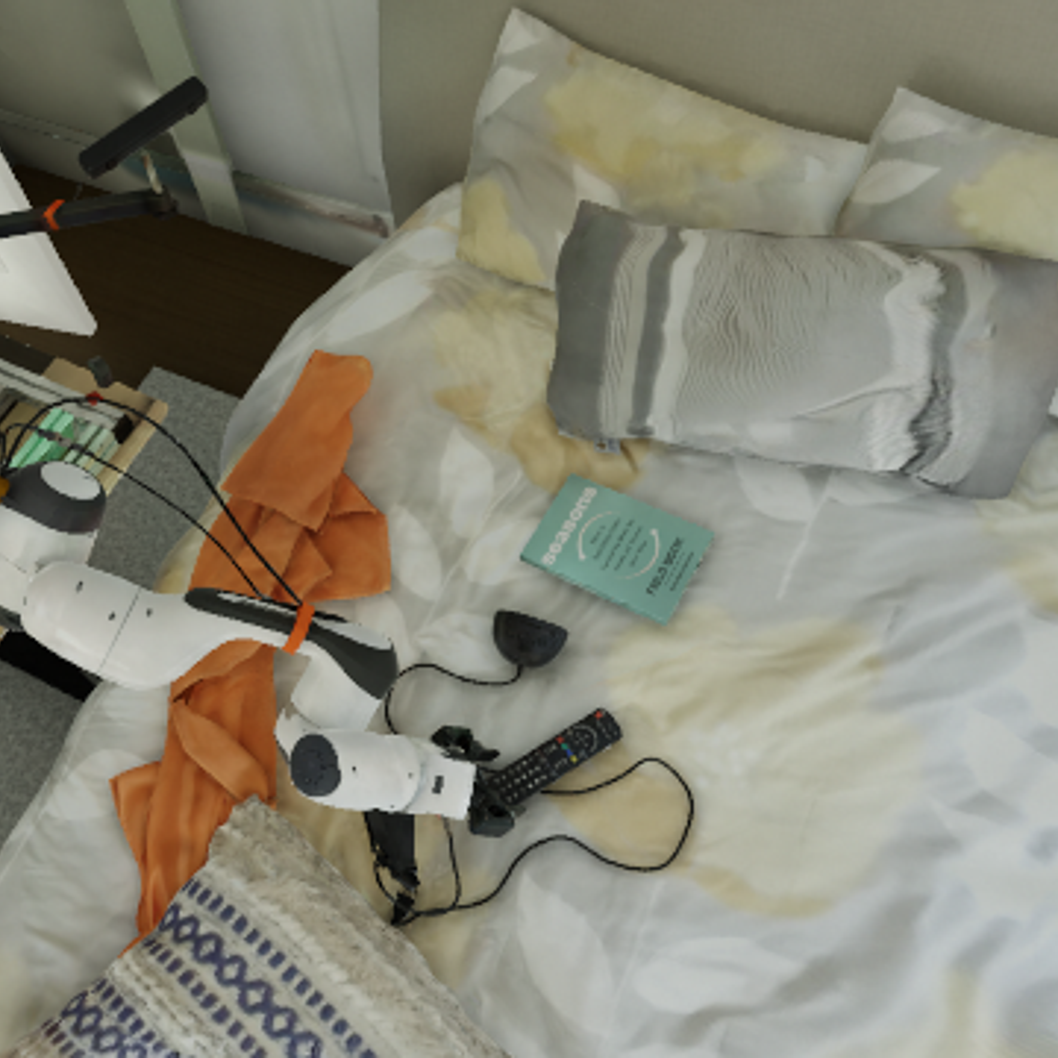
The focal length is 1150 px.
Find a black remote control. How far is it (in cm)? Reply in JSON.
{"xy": [583, 736], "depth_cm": 152.5}
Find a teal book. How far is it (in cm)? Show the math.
Pixel: (636, 574)
Edge pixels: (546, 514), (690, 580)
Size in the image = sqrt((690 - 546)**2 + (580 - 514)**2) = 158 px
Real size ~ 22.8 cm
Distance from the camera = focal length * real size / size in the image = 1150 * 22.8 / 158 = 165.9 cm
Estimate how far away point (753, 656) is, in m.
1.563
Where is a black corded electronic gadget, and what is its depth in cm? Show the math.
Pixel: (533, 653)
Edge pixels: (491, 629), (559, 652)
Size in the image = sqrt((559 - 491)**2 + (652 - 629)**2) = 72 px
Real size ~ 9.8 cm
Distance from the camera = focal length * real size / size in the image = 1150 * 9.8 / 72 = 156.5 cm
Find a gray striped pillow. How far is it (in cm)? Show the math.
Pixel: (894, 342)
Edge pixels: (558, 321), (1057, 383)
Size in the image = sqrt((1057 - 558)**2 + (383 - 321)**2) = 503 px
Real size ~ 67.5 cm
Distance from the camera = focal length * real size / size in the image = 1150 * 67.5 / 503 = 154.3 cm
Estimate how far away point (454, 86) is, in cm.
199.8
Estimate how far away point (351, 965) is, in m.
1.309
